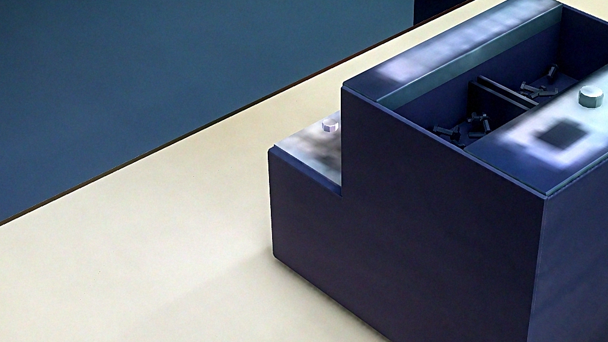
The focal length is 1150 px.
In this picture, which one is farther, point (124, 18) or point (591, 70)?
point (124, 18)

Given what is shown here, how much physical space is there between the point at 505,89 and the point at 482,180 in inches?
3.16

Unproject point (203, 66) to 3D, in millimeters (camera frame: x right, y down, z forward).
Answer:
(-196, -203, 2230)

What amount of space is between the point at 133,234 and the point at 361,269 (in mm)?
144

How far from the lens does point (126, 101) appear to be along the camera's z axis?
213.5 cm

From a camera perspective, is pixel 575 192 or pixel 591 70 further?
pixel 591 70

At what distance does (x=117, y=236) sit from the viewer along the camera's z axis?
61.3cm

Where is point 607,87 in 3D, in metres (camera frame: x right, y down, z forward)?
(0.127, -0.035, 0.479)

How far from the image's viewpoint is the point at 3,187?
75.67 inches

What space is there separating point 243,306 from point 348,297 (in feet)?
0.176

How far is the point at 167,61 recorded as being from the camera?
224.9 cm

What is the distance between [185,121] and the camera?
2.073 metres

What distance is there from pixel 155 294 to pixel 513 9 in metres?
0.224

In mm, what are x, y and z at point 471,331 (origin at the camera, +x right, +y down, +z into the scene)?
(71, 68, 487)

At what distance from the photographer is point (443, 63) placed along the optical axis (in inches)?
19.59

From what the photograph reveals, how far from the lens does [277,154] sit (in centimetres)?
55.0

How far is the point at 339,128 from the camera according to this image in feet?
1.848

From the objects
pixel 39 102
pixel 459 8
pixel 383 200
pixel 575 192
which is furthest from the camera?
pixel 39 102

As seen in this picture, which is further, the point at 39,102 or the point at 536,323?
the point at 39,102

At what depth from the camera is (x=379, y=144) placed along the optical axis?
482mm

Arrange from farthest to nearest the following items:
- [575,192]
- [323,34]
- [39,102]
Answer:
[323,34] > [39,102] > [575,192]

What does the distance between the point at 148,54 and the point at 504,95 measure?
1.820 m

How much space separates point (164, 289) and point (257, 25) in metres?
1.818
